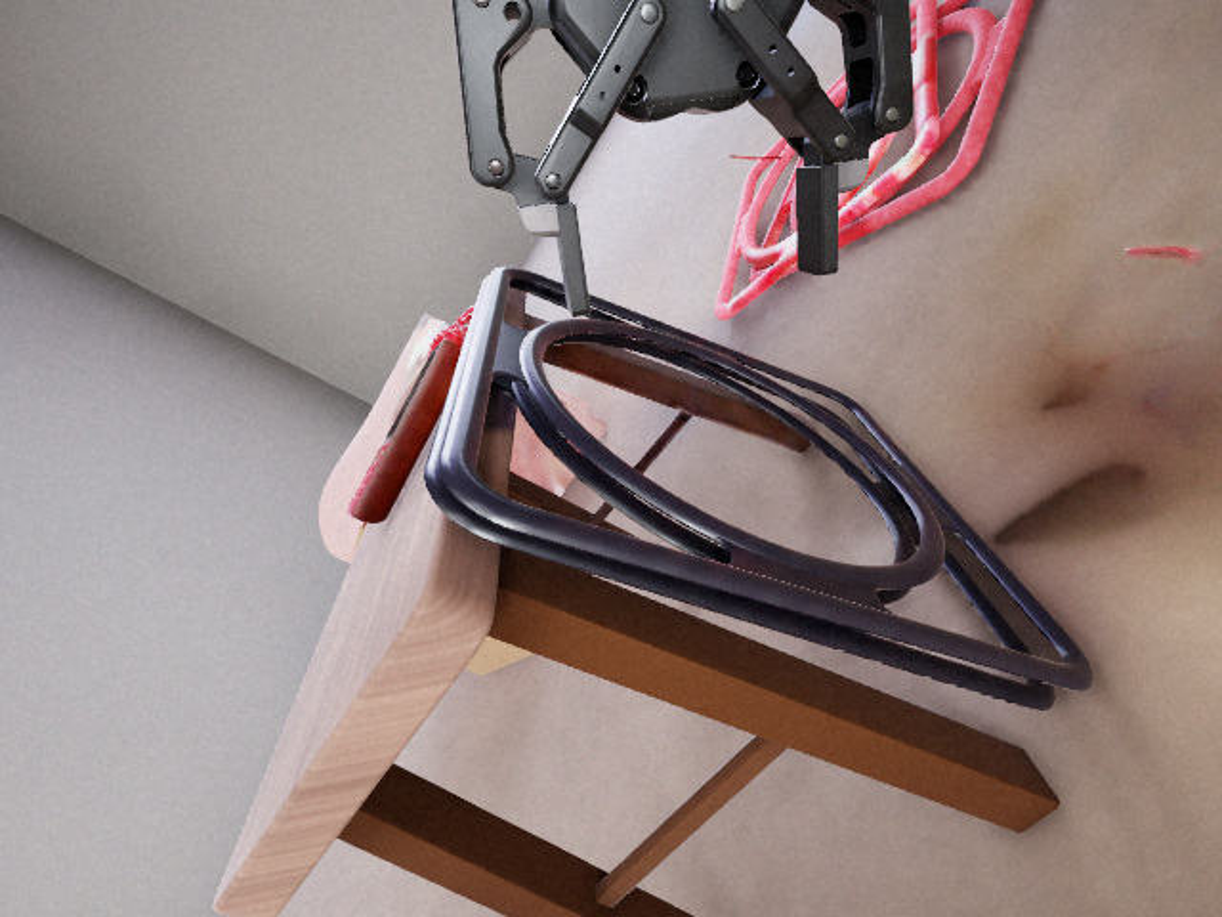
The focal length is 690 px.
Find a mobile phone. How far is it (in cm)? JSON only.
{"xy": [396, 449], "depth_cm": 40.5}
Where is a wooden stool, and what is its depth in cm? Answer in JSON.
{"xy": [405, 602], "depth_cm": 23.6}
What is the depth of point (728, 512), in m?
0.684
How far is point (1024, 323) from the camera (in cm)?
47.2
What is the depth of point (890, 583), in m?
0.318
